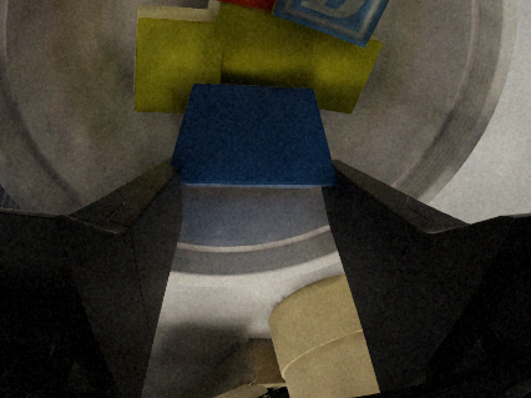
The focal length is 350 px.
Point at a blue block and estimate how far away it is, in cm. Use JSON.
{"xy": [217, 147], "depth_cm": 9.7}
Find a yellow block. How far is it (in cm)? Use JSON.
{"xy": [161, 35], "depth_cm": 9.3}
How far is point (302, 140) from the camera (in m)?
0.099
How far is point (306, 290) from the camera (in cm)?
22.9
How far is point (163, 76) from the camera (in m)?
0.100
